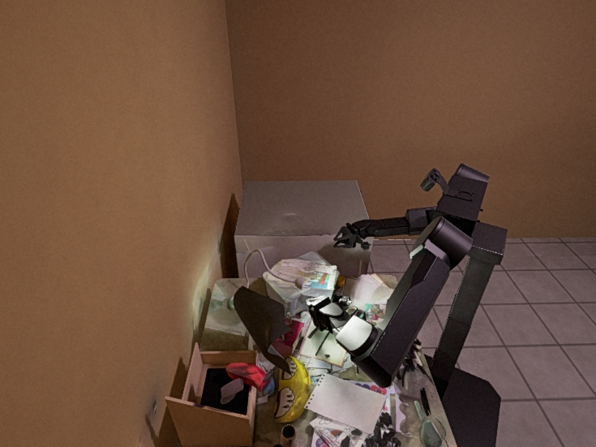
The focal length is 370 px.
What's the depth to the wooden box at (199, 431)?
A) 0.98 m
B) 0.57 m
A) 0.98 m
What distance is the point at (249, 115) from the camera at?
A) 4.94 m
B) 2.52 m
B) 2.52 m
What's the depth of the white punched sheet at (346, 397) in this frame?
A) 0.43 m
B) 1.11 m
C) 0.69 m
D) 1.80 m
B) 1.11 m
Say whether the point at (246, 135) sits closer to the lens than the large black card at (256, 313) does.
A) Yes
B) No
B) No
